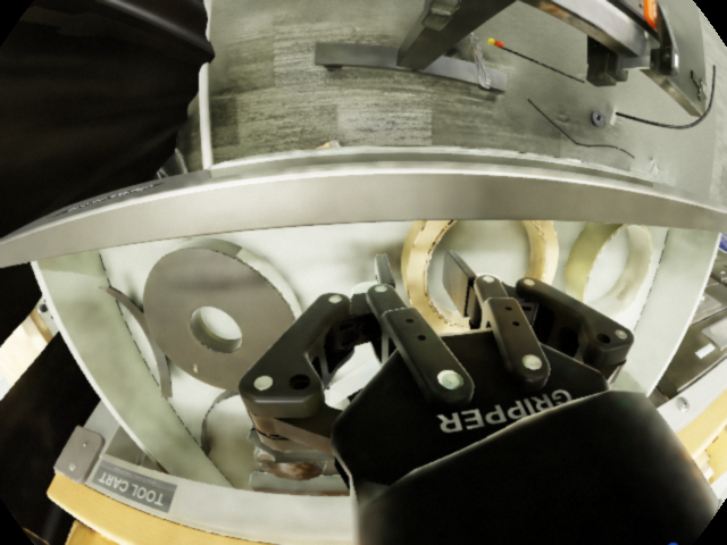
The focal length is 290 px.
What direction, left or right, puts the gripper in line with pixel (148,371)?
left
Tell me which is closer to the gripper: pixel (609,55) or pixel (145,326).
pixel (145,326)
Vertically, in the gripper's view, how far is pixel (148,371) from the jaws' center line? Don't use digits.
down ten centimetres
